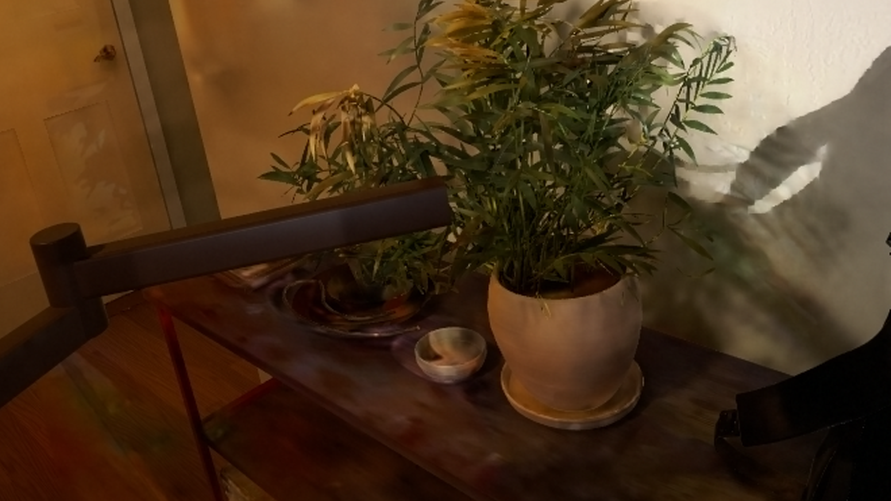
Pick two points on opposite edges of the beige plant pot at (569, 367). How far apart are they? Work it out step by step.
Real size ≈ 15.2 cm
Edge pixels: (492, 332), (637, 348)
Size in pixels = sqrt((637 - 492)^2 + (348 - 332)^2) = 146 px
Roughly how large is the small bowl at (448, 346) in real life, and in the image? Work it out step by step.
Real size ≈ 9.2 cm
Edge pixels: (415, 353), (485, 353)
Size in pixels = 485 - 415 = 70 px
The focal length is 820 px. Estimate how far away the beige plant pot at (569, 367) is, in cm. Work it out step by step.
Depth = focal length * real size / size in pixels = 820 * 15.2 / 146 = 85.4 cm
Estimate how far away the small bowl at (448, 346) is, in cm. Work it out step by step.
Depth = focal length * real size / size in pixels = 820 * 9.2 / 70 = 107.8 cm
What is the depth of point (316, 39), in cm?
138.8
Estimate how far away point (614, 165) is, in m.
1.020
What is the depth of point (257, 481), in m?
1.358
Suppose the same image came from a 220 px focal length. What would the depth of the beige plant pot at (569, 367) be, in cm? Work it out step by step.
Depth = focal length * real size / size in pixels = 220 * 15.2 / 146 = 22.9 cm
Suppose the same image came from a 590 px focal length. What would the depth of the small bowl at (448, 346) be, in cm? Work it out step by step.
Depth = focal length * real size / size in pixels = 590 * 9.2 / 70 = 77.5 cm
